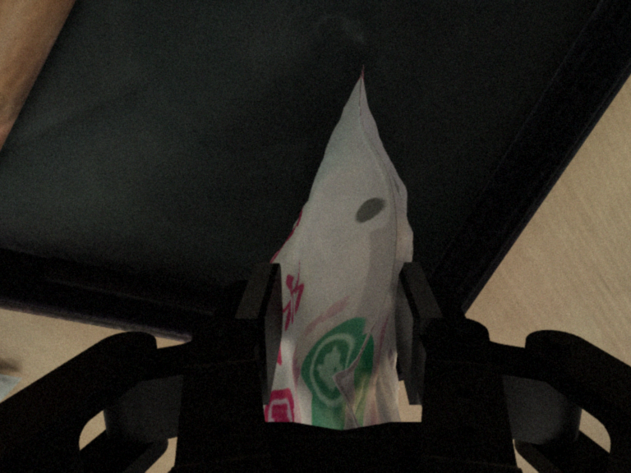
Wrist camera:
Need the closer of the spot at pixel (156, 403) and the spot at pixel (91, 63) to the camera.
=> spot at pixel (156, 403)
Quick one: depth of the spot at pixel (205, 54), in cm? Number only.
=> 22.9
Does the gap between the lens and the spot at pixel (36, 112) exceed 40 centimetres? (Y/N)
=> N
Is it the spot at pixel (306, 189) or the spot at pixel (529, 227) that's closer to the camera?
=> spot at pixel (306, 189)
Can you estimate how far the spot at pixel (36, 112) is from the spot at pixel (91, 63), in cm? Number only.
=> 3.1
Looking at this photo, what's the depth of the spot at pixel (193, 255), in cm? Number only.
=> 27.8
